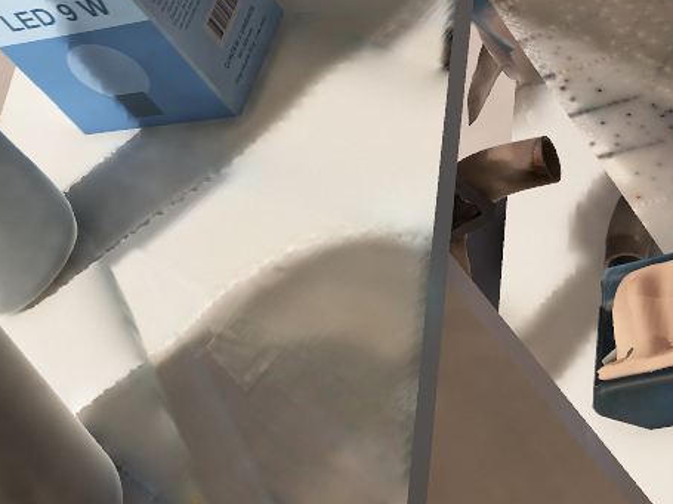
How far does the camera sit from the spot at pixel <632, 390>? I need it in m. Leave out the unit.
1.32
Report the depth value at the spot at pixel <586, 281>. I need it in m. Leave out the unit.
1.48
The spot at pixel <658, 96> is how far from the camera? I need it in m. Leave out the unit.
1.27
camera to the spot at pixel <518, 67> distance pls
I need it in m. Leave out the unit.
1.65
